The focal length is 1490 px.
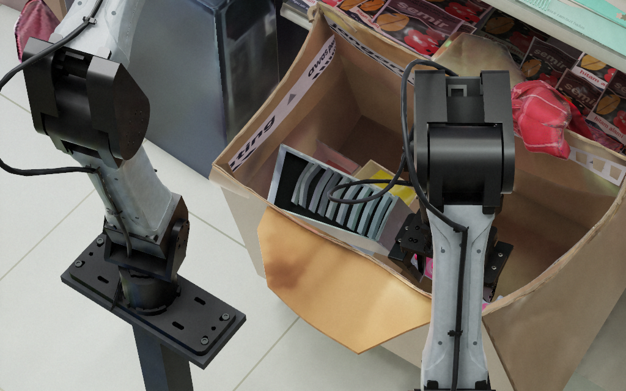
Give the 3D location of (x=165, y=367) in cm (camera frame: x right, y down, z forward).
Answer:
(-17.7, 20.7, 179.5)

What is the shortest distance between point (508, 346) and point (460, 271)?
34.9 cm

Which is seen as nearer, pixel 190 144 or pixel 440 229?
pixel 440 229

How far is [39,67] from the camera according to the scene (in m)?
1.326

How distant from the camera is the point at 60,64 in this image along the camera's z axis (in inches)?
53.02

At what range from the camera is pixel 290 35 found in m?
2.237

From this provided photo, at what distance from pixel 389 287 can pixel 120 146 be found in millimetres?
440

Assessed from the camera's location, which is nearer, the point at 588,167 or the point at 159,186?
the point at 159,186

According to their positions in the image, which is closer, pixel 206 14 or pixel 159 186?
pixel 159 186

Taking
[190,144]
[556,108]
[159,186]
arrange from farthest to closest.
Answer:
[190,144]
[556,108]
[159,186]

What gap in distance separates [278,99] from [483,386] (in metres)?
0.529

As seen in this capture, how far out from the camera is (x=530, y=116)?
5.477 feet

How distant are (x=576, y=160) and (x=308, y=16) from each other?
369 mm

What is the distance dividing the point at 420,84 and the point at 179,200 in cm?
33.3

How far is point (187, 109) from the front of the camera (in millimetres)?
2242

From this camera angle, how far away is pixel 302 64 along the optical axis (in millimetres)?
1845

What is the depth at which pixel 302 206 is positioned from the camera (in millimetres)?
1912

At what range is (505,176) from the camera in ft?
4.499

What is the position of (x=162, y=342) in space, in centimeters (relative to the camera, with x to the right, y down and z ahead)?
(-17.0, 16.6, 168.7)

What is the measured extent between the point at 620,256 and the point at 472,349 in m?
0.464

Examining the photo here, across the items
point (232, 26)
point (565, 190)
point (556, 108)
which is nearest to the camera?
point (556, 108)

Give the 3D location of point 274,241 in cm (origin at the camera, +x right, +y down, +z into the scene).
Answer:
(-4.5, 5.3, 173.0)

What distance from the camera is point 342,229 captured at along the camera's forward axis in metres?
1.883
